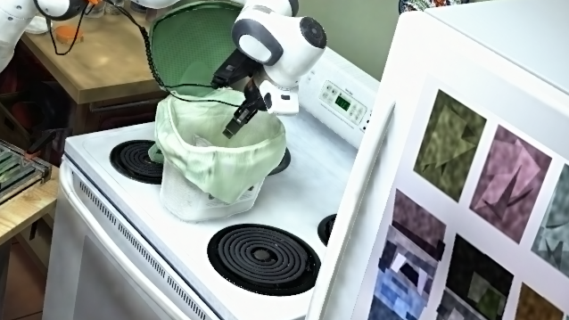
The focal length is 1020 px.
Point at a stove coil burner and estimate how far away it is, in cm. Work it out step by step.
Position in the image: (270, 274)
Edge pixels: (220, 240), (312, 272)
Span in the image = √((312 - 220)² + (272 - 240)²) = 97 px
Physical span ≈ 20.6 cm
Distance = focal length · physical span / span in the image = 1020 · 20.6 / 97 = 216.6 cm
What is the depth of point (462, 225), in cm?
133.5
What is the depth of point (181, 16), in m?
2.200
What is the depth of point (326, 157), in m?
2.575
